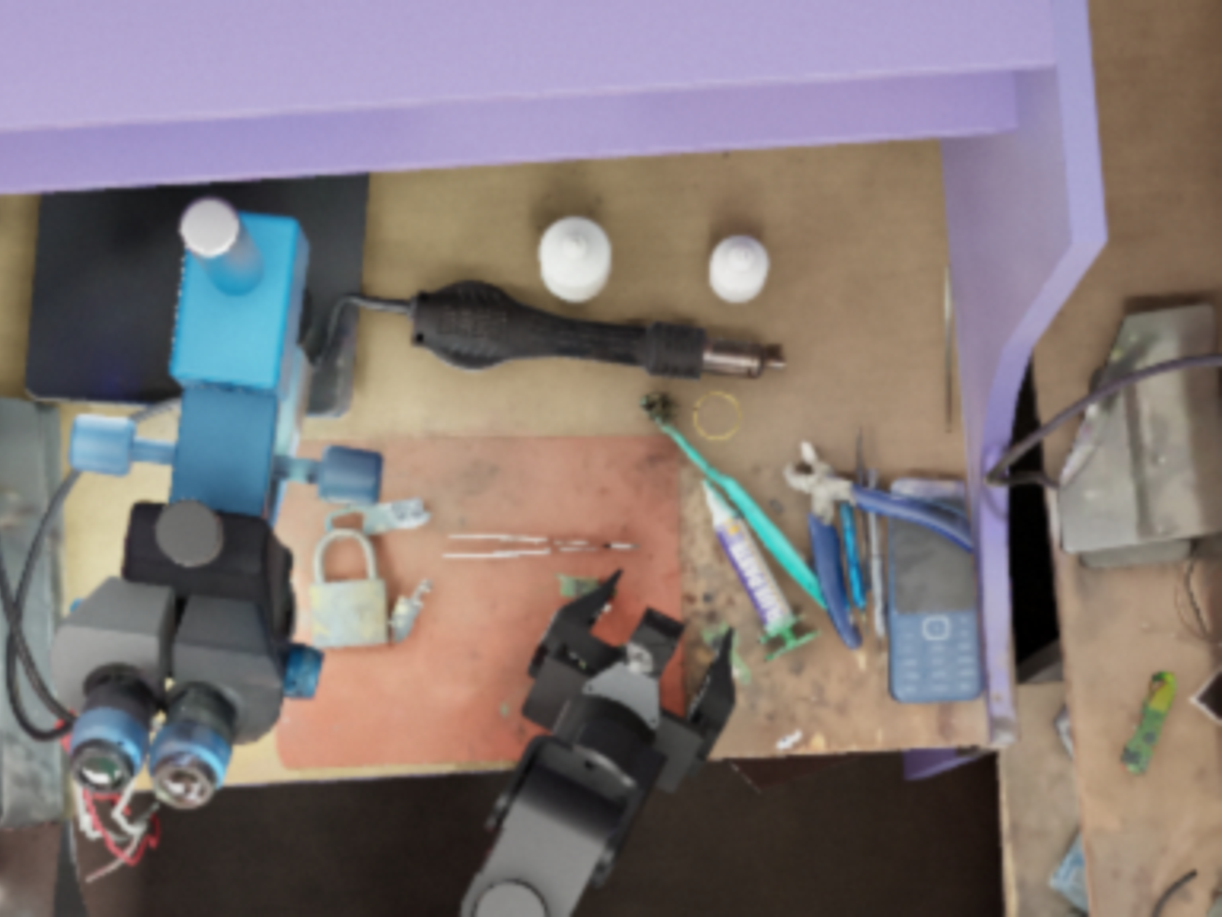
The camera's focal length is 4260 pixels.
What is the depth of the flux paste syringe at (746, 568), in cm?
255.6
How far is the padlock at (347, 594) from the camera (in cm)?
259.1
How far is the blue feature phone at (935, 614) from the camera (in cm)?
256.6
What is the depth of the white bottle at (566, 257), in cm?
249.5
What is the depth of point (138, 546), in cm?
231.3
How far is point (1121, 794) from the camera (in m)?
2.555
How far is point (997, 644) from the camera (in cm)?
254.1
